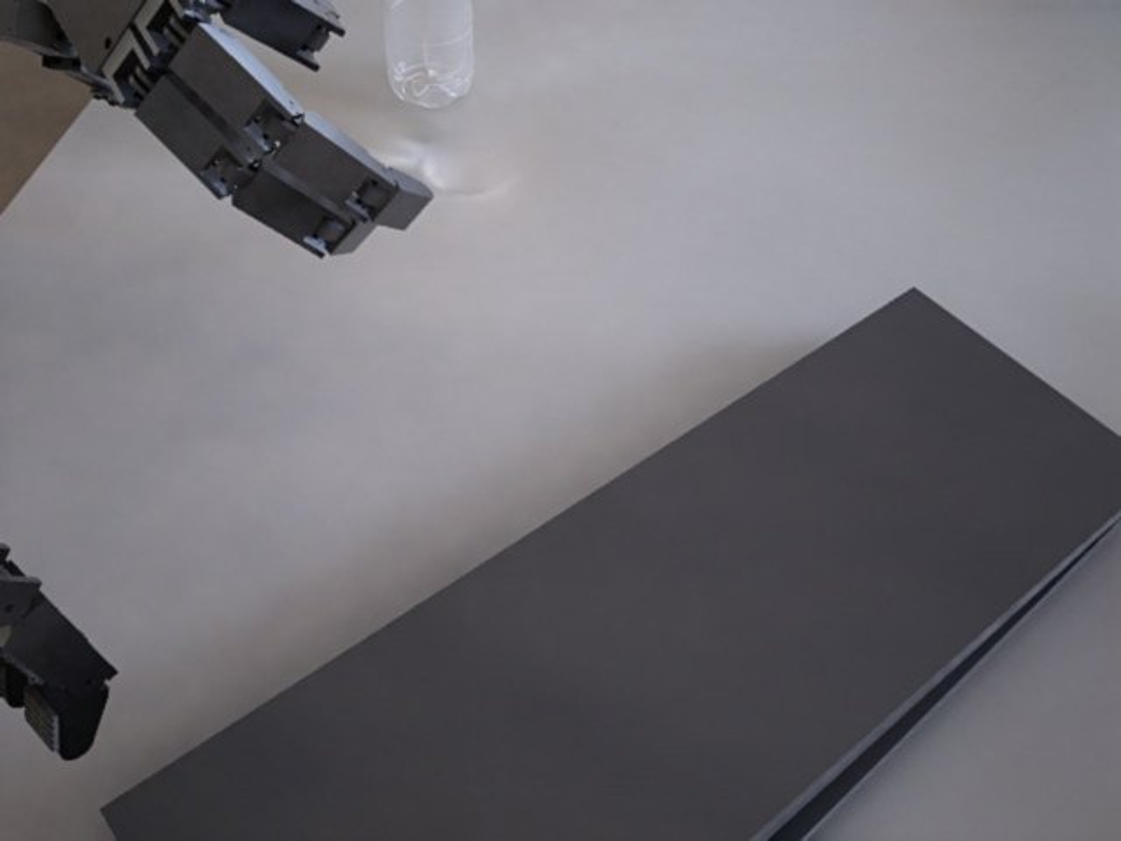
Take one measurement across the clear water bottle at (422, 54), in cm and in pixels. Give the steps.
Actual span ≈ 6.1 cm
Opposite edges: (385, 54), (472, 54)
Apparent span = 472 − 385 = 87 px
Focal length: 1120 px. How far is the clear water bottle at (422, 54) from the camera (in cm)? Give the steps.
Distance = focal length × actual span / apparent span = 1120 × 6.1 / 87 = 78.5 cm
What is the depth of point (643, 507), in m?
0.539
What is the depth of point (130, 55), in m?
0.510
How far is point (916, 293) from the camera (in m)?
0.646
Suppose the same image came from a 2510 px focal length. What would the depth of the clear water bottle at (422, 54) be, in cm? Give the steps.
Distance = focal length × actual span / apparent span = 2510 × 6.1 / 87 = 176.0 cm
